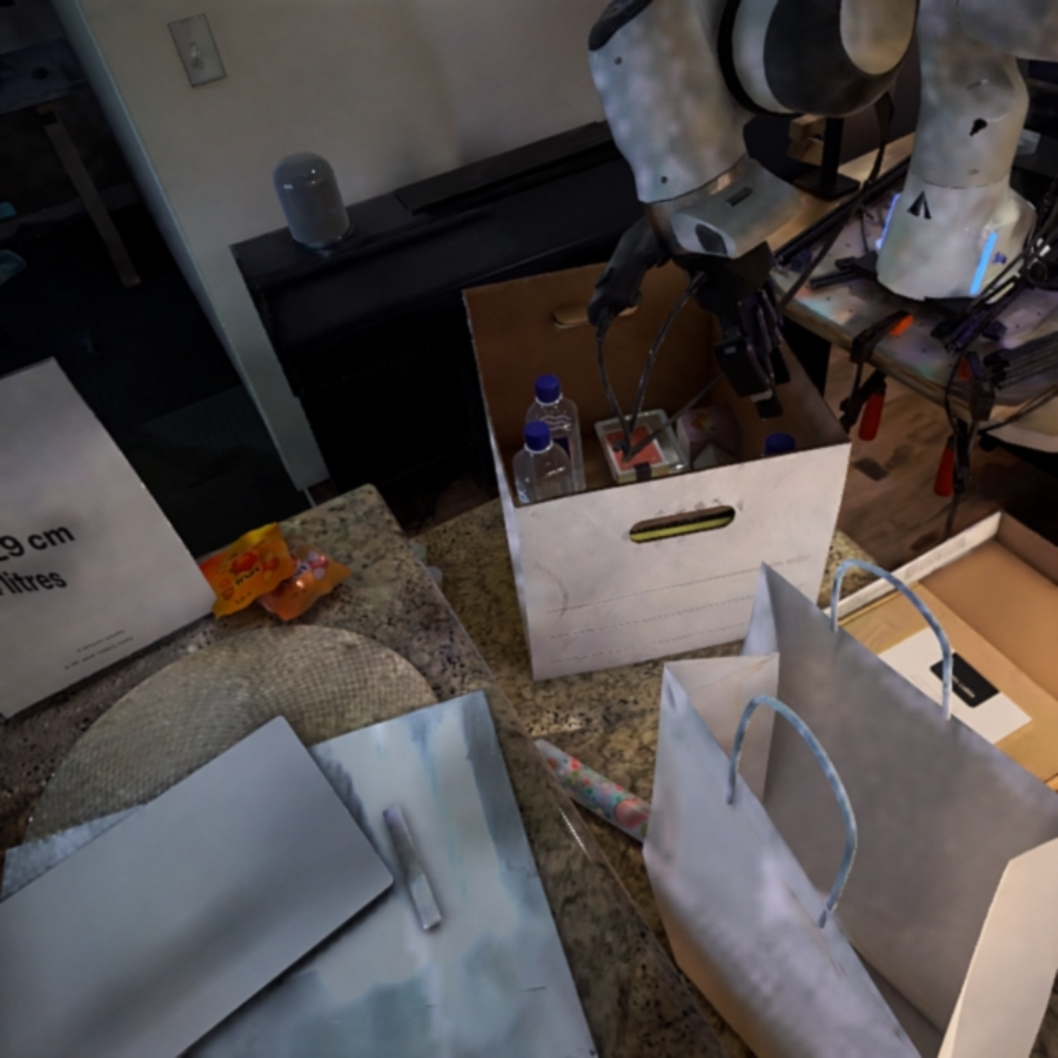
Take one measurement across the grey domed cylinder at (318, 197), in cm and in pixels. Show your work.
True size ≈ 12.7 cm
Edges: (282, 210), (339, 191)
Size in pixels = √((339 - 282)² + (210 - 191)²) = 60 px
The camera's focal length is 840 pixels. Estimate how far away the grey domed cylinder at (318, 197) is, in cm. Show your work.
Depth = focal length · true size / size in pixels = 840 · 12.7 / 60 = 177.8 cm
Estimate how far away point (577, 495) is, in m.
0.736
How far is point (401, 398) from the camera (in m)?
2.283
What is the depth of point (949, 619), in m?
0.876
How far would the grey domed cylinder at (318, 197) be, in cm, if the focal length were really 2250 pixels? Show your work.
Depth = focal length · true size / size in pixels = 2250 · 12.7 / 60 = 476.2 cm
